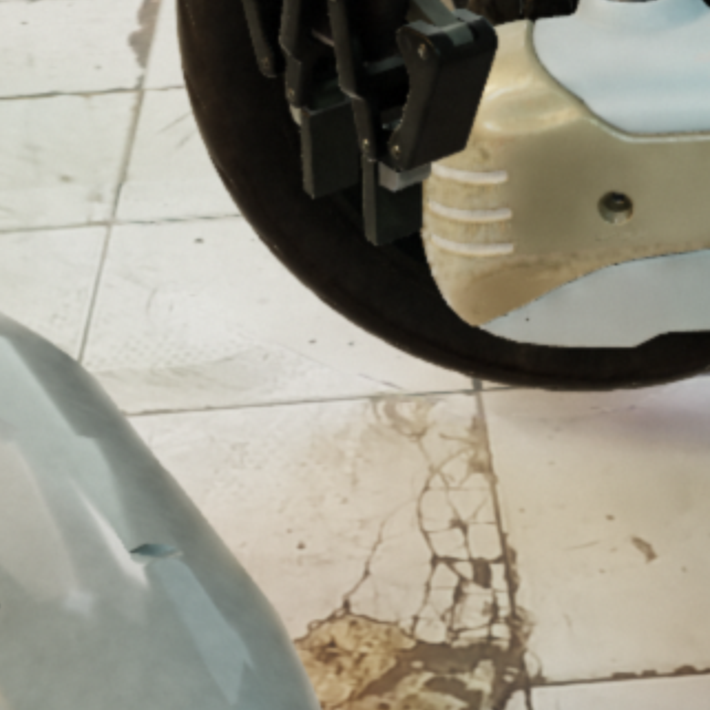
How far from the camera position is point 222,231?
4.508 ft

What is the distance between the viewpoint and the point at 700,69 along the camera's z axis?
29.68 inches

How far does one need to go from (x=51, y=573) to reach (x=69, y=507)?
0.026 metres

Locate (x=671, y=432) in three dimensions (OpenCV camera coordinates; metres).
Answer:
(0.222, 0.054, 1.084)

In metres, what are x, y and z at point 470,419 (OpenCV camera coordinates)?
(0.082, 0.046, 1.113)

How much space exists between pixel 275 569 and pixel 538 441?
8.49 inches

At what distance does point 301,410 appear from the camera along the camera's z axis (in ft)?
3.727

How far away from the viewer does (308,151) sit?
613 millimetres

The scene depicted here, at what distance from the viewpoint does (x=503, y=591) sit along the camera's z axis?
3.145 ft

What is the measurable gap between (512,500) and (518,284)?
23.6 cm

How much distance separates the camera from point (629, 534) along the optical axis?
99.6cm

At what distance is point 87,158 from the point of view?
1.516 meters

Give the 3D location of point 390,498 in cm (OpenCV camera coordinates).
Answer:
(2.4, 9.6, 104.3)

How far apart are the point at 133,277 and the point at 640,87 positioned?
0.645 m

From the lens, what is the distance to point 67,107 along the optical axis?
1.621 meters

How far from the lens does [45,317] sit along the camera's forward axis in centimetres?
126.9

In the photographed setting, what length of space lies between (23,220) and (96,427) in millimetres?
1008

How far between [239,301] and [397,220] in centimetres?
68.5
